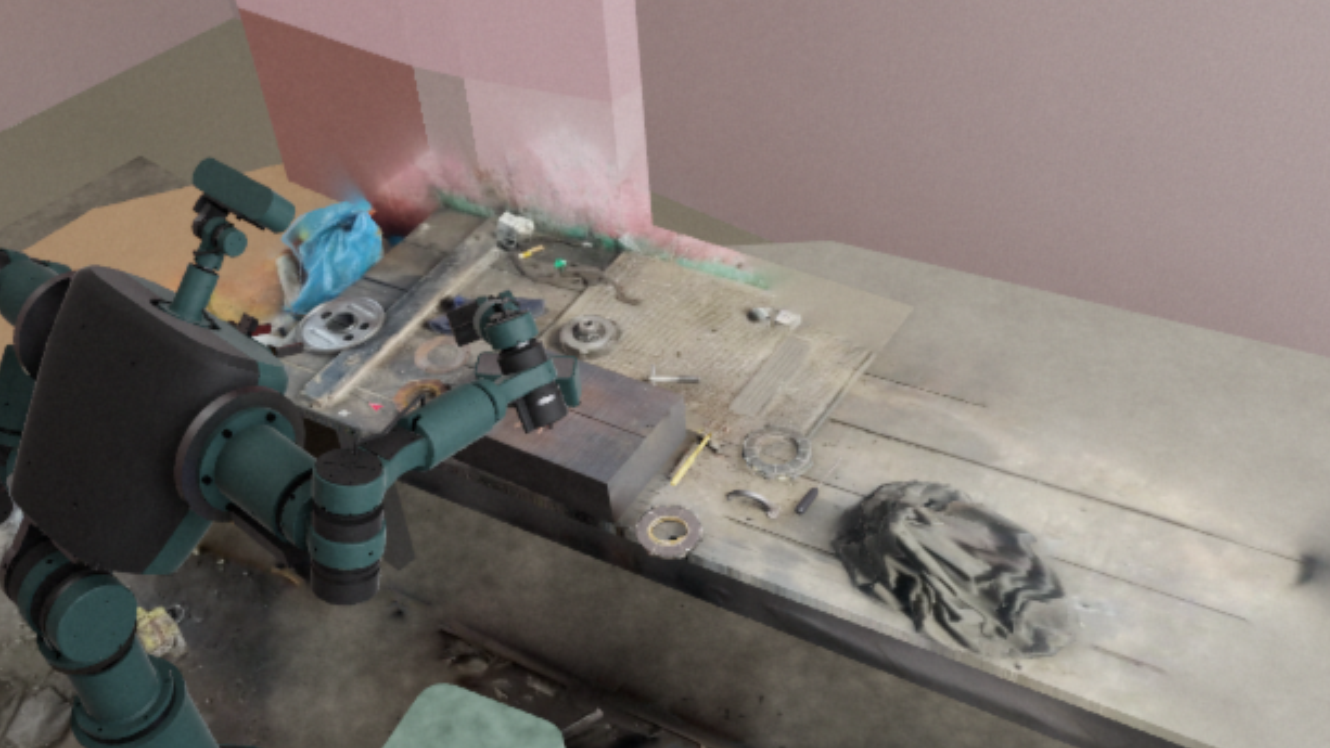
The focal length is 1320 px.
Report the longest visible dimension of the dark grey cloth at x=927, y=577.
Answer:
Around 1.3ft.
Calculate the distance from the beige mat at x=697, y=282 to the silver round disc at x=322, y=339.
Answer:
Around 2.4ft.
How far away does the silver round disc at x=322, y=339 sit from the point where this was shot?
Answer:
Around 8.2ft.
